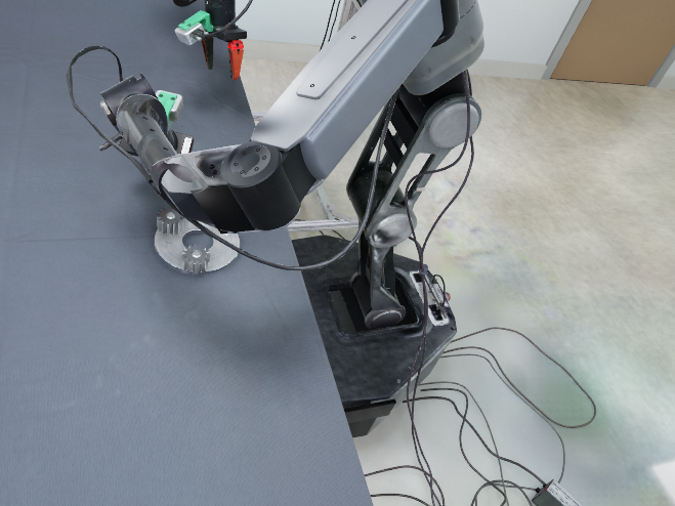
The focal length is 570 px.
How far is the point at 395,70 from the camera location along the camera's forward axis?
0.677 m

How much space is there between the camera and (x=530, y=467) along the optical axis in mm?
1830

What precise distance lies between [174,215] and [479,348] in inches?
58.24

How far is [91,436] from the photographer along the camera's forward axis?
0.702 metres

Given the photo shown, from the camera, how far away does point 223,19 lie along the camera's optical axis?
1.084 metres

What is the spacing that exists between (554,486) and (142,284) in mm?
1410

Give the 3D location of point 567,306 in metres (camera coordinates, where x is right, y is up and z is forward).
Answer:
(0.967, -0.225, 2.392)

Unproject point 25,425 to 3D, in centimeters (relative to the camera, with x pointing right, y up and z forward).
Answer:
(-37.5, -20.7, 69.3)

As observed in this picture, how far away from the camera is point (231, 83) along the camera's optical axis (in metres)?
1.316

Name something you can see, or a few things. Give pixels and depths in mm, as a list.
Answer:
- silver gear (199,264): 887 mm

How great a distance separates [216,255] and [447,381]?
1278 millimetres

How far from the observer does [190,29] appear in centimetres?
106.0

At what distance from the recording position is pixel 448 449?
1809 millimetres

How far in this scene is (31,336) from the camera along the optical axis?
2.540 feet

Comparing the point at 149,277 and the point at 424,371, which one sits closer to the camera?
the point at 149,277

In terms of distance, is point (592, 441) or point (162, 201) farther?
point (592, 441)

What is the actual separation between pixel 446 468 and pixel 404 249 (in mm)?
936

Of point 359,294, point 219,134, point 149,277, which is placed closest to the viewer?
point 149,277
